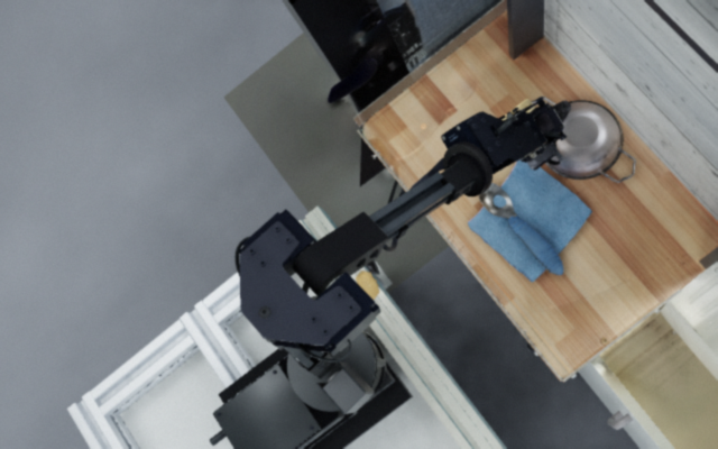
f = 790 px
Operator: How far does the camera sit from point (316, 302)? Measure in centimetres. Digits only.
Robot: 55
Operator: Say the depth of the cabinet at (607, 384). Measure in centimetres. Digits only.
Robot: 94
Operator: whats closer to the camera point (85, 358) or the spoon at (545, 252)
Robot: spoon at (545, 252)
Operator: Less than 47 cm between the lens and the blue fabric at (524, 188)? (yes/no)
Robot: No
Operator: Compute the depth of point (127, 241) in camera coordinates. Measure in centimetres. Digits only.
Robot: 160
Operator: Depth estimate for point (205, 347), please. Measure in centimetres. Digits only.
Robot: 99
